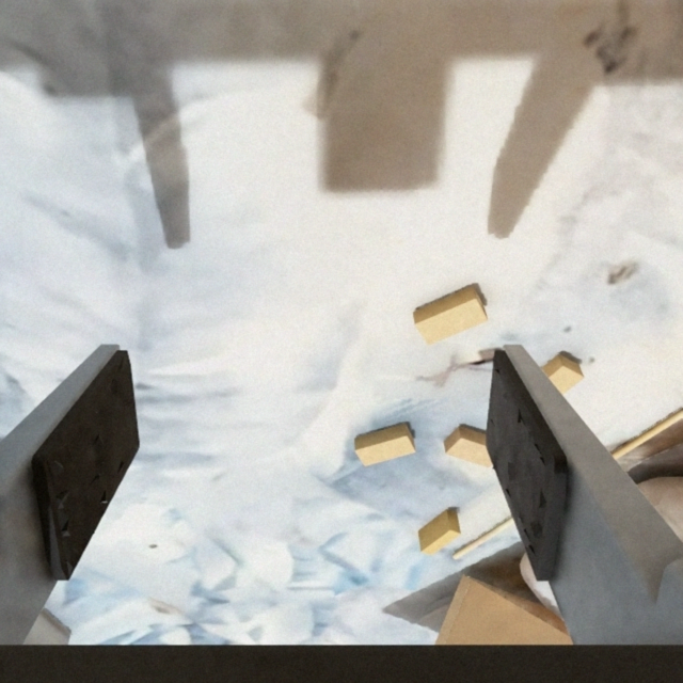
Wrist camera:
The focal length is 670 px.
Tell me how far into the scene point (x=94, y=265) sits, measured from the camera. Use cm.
Roughly 18.8 cm from the viewpoint.
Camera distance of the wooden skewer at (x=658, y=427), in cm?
24.4 cm or so.
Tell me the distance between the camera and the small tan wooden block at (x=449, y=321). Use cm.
That's 19.9 cm.
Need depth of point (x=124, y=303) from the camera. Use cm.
Maybe 19.8 cm.
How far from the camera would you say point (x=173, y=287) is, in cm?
It's roughly 19.5 cm from the lens.
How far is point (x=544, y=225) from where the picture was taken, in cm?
It's roughly 18.5 cm from the lens.
